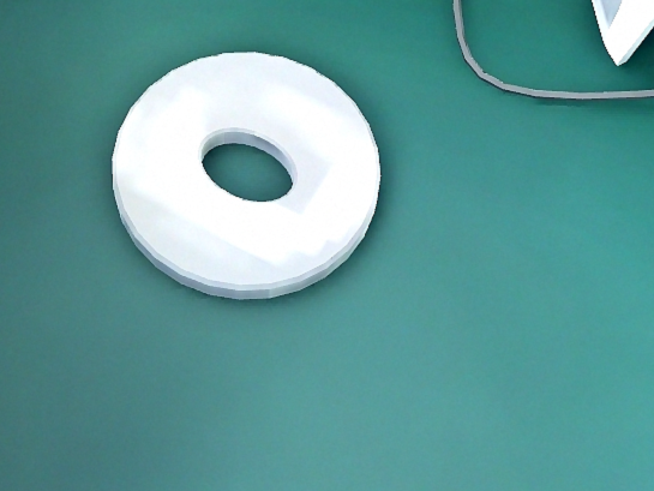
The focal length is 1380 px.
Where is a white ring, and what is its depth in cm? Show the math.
Position in the image: (273, 256)
Edges: (112, 181), (380, 170)
Apparent size = sqrt((380 - 112)^2 + (181 - 170)^2) = 268 px
Actual size ≈ 4.3 cm
Depth = focal length * actual size / apparent size = 1380 * 4.3 / 268 = 22.1 cm
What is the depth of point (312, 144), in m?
0.224
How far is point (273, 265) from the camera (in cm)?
21.5
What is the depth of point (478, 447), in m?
0.212
